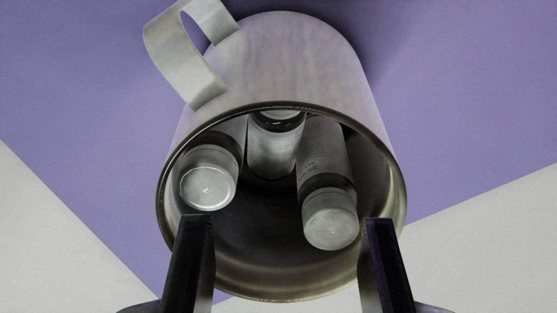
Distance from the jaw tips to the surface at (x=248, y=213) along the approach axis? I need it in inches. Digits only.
2.9
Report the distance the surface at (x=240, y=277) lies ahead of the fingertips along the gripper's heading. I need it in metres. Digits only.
0.035
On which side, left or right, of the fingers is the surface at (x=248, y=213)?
left
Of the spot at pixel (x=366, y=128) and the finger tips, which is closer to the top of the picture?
the spot at pixel (x=366, y=128)
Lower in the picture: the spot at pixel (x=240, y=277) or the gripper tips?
the spot at pixel (x=240, y=277)
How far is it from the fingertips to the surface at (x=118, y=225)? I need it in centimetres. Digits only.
19.3
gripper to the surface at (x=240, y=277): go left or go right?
left
